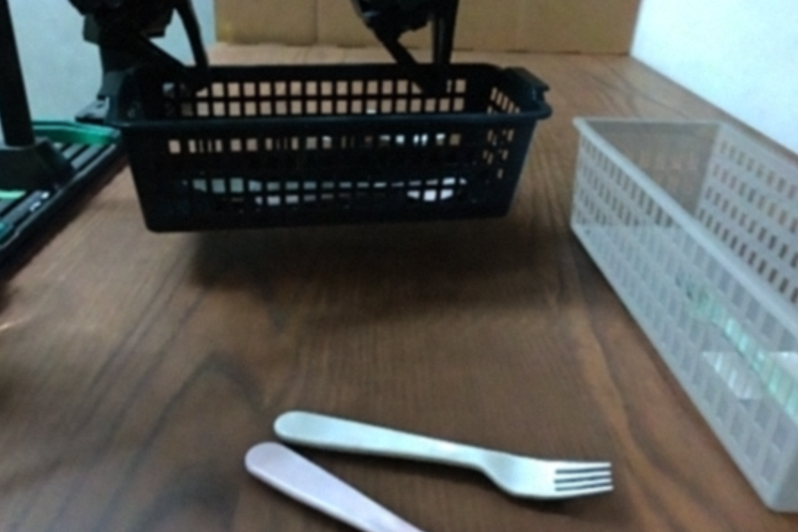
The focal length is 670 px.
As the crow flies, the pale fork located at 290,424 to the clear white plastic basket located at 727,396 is 217 millimeters.
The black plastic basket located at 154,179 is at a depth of 438 millimeters.
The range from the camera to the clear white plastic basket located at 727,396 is 333 millimeters.
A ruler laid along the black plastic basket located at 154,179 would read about 269 millimeters.
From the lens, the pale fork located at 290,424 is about 340 millimeters away.
